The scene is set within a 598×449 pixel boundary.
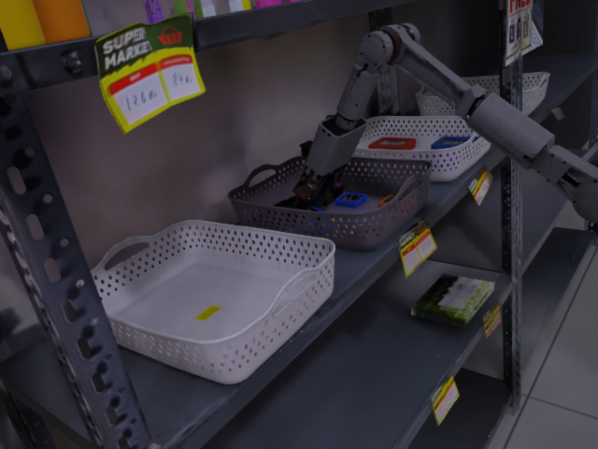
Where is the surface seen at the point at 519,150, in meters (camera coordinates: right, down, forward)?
(0.277, -0.093, 0.642)

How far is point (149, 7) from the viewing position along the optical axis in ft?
2.29

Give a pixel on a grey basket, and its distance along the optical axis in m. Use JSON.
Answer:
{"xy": [377, 190], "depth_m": 1.049}

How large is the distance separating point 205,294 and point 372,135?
0.74 metres

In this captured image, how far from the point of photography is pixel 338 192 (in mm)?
1069

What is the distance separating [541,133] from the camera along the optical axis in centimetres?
63.4

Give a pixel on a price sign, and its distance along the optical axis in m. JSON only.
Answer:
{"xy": [420, 243], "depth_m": 0.897}

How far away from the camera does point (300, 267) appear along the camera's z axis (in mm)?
775

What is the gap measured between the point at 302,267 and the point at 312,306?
0.359 ft

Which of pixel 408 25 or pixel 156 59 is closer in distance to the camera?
pixel 156 59

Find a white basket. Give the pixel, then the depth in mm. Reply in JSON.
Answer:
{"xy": [212, 318], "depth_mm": 728}

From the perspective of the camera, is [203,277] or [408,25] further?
[203,277]

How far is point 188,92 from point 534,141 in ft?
1.39

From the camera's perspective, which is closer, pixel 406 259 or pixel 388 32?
pixel 388 32

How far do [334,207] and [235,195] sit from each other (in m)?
0.20

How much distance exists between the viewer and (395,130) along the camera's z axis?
1.34 meters

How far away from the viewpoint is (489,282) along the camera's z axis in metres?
1.36

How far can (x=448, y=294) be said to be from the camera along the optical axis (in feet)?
4.40

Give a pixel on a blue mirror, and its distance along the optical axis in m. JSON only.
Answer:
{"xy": [356, 198], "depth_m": 1.015}

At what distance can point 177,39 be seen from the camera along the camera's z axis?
45.8 centimetres

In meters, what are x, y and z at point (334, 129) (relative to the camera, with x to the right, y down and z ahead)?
(0.054, -0.143, 0.775)
